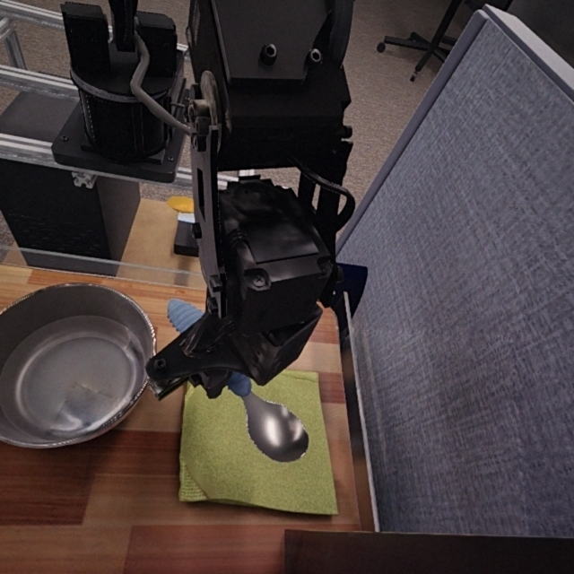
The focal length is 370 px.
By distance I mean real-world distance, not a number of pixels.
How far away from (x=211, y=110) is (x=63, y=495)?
0.877ft

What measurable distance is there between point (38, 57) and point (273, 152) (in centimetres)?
186.2

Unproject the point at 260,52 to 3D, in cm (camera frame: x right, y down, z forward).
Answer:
(-0.6, -5.6, 8.7)

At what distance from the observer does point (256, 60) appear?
87mm

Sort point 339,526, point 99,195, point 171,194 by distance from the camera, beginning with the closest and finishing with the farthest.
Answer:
point 339,526, point 99,195, point 171,194

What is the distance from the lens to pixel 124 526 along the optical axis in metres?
0.240

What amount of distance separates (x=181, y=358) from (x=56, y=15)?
0.739 metres

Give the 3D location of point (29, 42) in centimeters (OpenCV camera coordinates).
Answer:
(-104.4, -99.0, 148.7)

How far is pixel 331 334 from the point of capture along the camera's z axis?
369mm

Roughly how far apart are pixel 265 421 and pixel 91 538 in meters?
0.134

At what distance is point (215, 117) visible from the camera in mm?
92

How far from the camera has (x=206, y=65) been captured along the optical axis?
0.326 feet

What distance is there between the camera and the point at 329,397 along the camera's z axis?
1.077 ft

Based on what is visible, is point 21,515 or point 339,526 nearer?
point 21,515

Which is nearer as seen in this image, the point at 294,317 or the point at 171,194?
the point at 294,317

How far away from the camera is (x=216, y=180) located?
0.101 meters

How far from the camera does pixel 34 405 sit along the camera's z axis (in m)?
0.266
